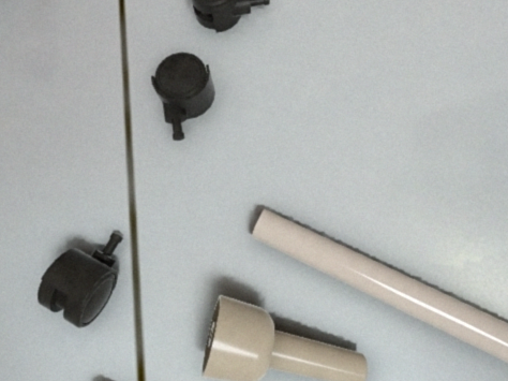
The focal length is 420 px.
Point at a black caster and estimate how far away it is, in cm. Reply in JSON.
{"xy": [93, 282], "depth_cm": 22.9}
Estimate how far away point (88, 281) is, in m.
0.229
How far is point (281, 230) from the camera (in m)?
0.243
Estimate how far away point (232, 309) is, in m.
0.215
